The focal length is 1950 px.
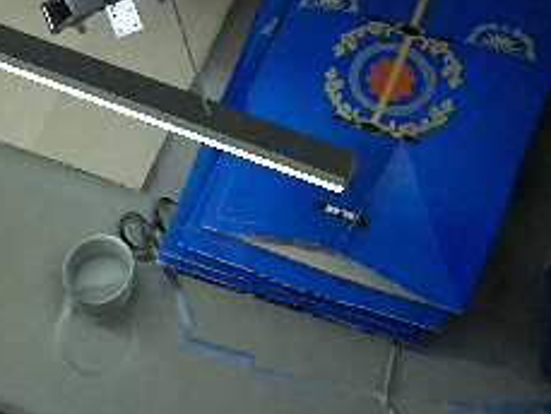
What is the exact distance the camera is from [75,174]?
84.61 inches

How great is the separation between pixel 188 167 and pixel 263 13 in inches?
7.52

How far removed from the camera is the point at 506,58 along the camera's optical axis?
81.57 inches

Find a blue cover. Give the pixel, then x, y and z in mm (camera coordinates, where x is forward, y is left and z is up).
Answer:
(251, 258), at (2015, 25, -53)

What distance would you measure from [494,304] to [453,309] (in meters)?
0.096

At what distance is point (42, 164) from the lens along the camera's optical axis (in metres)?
2.158

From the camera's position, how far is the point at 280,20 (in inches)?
84.15

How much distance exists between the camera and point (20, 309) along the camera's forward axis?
2094 mm

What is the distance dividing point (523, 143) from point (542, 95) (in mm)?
59

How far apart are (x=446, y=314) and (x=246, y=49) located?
0.367 m

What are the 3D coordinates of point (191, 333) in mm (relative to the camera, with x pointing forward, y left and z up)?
(2063, 89, -134)

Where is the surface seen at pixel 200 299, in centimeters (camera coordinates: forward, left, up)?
(207.7, 7.9, -9.9)

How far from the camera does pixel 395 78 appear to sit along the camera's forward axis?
2077 millimetres

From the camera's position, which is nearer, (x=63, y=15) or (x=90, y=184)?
(x=63, y=15)

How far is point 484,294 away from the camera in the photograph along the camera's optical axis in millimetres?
2046

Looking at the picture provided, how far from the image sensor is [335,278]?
2.000 metres
